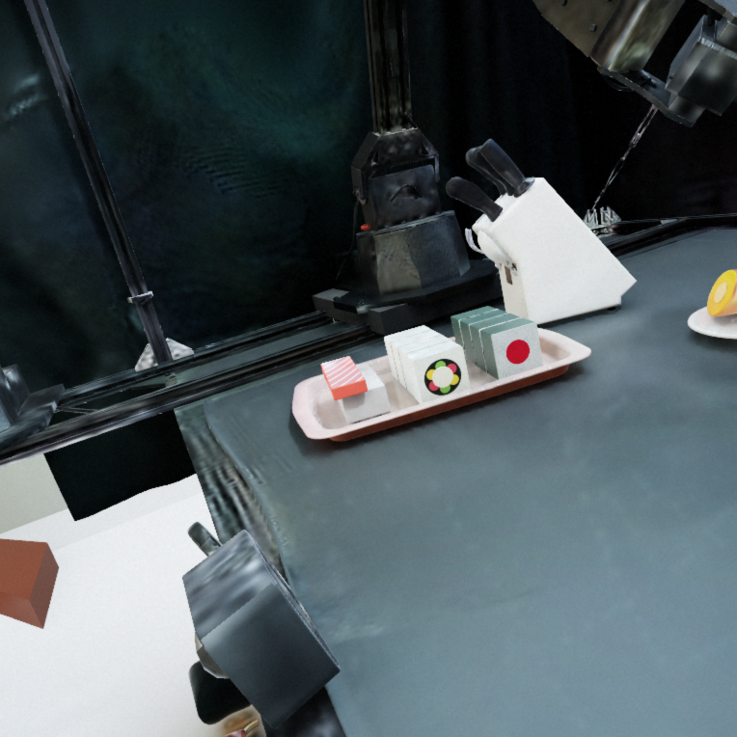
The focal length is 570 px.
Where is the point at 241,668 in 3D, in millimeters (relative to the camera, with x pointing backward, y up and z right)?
(-170, -90, -38)

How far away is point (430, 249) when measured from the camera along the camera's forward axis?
64.5 centimetres

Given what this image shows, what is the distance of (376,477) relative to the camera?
33.5 centimetres

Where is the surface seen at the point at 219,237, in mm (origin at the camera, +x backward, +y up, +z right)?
(-750, 173, -198)

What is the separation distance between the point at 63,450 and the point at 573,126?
0.918 meters

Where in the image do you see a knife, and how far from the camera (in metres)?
[460, 191], 0.503 metres

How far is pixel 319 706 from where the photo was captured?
0.191 metres

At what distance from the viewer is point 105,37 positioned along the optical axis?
655 millimetres

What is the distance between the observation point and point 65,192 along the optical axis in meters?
0.687

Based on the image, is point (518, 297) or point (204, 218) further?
point (204, 218)

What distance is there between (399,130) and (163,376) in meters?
0.419

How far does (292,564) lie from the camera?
27.1 cm

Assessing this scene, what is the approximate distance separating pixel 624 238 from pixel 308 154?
1.523 ft

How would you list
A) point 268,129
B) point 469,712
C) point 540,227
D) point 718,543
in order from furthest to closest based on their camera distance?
point 268,129, point 540,227, point 718,543, point 469,712

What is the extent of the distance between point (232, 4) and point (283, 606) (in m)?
0.799

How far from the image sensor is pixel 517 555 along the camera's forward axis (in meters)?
0.240

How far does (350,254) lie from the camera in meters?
0.797

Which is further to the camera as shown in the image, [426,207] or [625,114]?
[625,114]
